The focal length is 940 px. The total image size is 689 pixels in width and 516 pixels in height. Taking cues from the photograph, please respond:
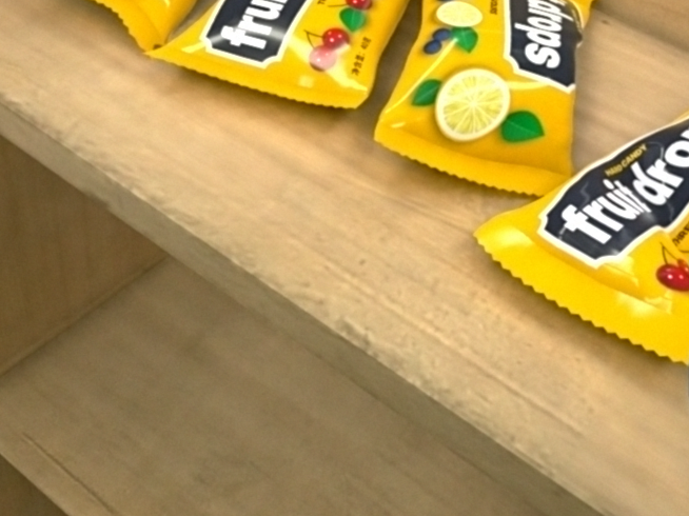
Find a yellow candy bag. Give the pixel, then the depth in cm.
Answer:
(340, 20), 27.9 cm

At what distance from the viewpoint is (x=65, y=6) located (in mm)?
300

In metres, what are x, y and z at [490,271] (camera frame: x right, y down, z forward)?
(0.037, 0.003, 0.237)

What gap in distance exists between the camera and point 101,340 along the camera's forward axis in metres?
0.485

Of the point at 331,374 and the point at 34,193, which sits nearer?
the point at 34,193

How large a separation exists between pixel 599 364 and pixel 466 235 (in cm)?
4.9

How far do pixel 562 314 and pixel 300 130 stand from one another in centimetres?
9.2

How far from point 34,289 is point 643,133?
0.294 m

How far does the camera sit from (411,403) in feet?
0.706

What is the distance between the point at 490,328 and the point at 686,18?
0.156 meters

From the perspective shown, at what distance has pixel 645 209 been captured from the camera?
243 mm

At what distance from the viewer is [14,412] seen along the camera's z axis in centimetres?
45.3

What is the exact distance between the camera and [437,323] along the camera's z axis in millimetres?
223

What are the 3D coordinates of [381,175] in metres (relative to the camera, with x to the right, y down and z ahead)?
(0.010, -0.023, 0.258)

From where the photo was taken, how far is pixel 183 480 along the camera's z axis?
43.5 cm

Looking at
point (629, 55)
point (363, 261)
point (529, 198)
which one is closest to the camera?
point (363, 261)

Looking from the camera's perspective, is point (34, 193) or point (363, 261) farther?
point (34, 193)

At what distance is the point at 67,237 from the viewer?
1.470 feet
